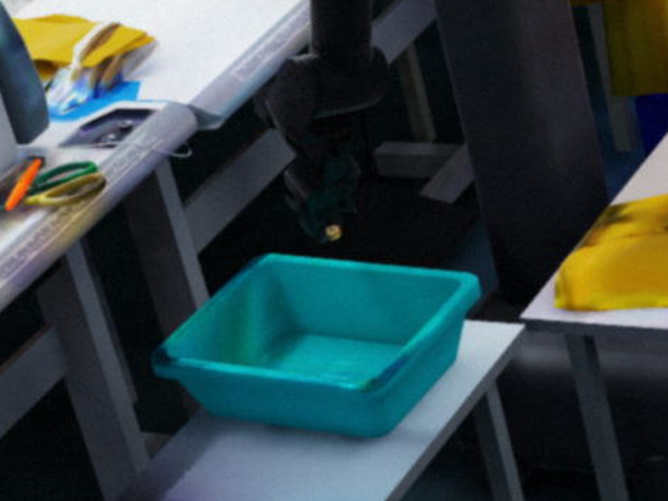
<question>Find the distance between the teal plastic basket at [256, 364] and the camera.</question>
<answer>3.38m</answer>
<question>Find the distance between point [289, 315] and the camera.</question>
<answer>3.42m</answer>
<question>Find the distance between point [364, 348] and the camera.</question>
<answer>3.35m</answer>
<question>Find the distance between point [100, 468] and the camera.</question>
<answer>3.78m</answer>
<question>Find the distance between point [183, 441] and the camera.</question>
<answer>3.25m</answer>
